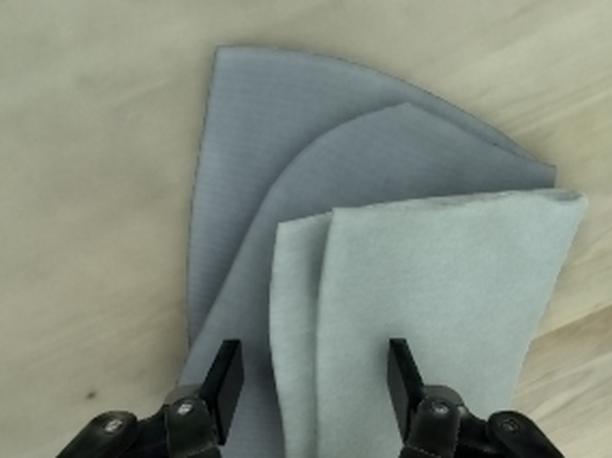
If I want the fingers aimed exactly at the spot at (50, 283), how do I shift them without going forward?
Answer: left 123 mm; up 23 mm
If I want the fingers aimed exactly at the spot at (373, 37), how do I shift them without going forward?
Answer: right 23 mm; up 122 mm
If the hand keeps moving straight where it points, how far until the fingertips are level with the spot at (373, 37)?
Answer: 37 mm
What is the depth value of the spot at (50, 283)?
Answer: 166 mm
